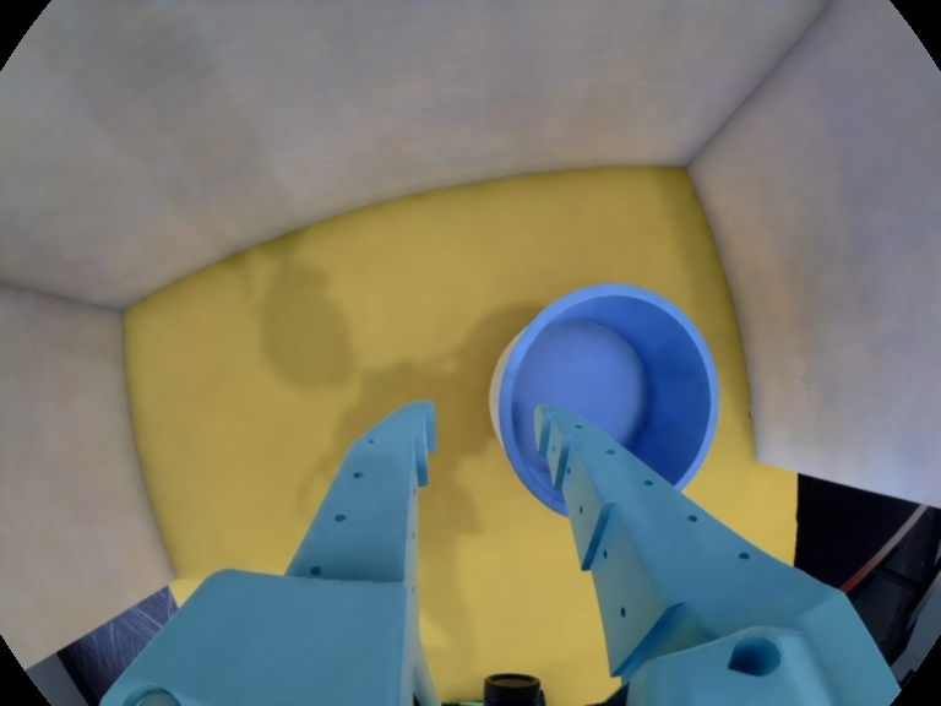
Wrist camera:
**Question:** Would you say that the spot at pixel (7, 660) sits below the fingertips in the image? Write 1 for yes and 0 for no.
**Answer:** 1

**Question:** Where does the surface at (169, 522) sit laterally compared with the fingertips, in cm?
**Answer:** left by 24.5

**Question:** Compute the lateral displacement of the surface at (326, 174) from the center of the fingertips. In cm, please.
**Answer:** left by 8.0

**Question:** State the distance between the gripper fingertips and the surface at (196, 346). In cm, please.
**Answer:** 24.6

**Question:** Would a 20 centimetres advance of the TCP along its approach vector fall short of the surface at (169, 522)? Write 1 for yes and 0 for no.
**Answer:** 0

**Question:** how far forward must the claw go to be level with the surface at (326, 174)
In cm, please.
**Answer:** 13.3

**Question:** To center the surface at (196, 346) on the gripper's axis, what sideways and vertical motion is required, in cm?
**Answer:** left by 20.1, down by 3.7

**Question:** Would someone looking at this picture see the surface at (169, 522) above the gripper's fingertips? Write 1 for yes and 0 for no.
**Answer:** 0

